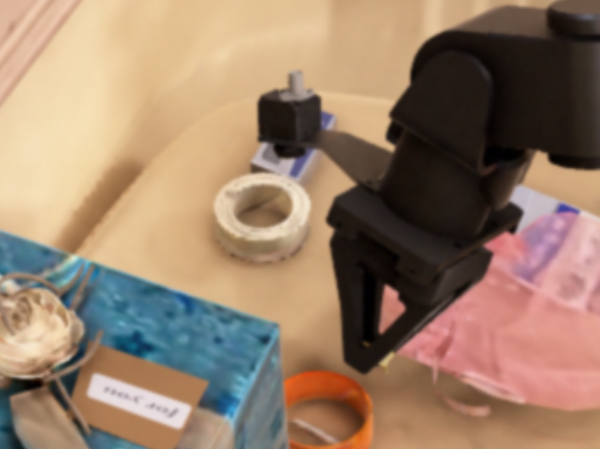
[request] how far away is the white spool @ column 269, row 193 from the camera in this shot
Reply in plain English.
[reply] Estimated at 6.1 feet.
[request] What's the depth to the spot at pixel column 346, row 369? Reply in plain English.
[reply] Estimated at 5.9 feet.
[request] Estimate the distance that separates the white spool @ column 269, row 193 and the spot at pixel column 306, row 367. Reply in plain English.
[reply] I'd say 0.4 feet.
[request] Distance of the spot at pixel column 421, row 55 relative to the spot at pixel column 332, row 69? Reply in plain English.
[reply] Around 2.1 feet.
[request] checking depth order, the spot at pixel column 332, row 69 or the spot at pixel column 306, row 367 nearer the camera? Reply in plain English.
[reply] The spot at pixel column 306, row 367, by the look of it.
[request] How much is the distance from the spot at pixel column 16, row 85 to the spot at pixel column 346, row 369? Reply in plain English.
[reply] Roughly 0.8 feet in a straight line.
[request] For this image, determine the depth of the spot at pixel column 232, row 256. Reply in plain English.
[reply] It's roughly 6.1 feet from the lens.
[request] Guess how far the spot at pixel column 65, row 132 is from the lens. Reply in plain English.
[reply] Depth: 6.1 feet.
